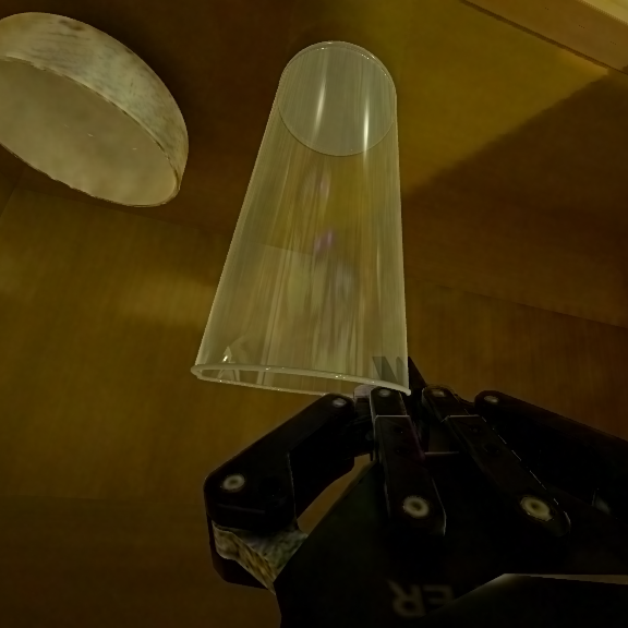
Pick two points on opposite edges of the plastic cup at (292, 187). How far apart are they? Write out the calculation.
Physical size ≈ 18.7 cm
Endpoints: (288, 63), (301, 393)
Apparent size = √((301 − 288)² + (393 − 63)²) = 330 px
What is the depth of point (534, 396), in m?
0.443
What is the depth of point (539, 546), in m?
0.065
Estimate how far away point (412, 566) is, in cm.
6.4
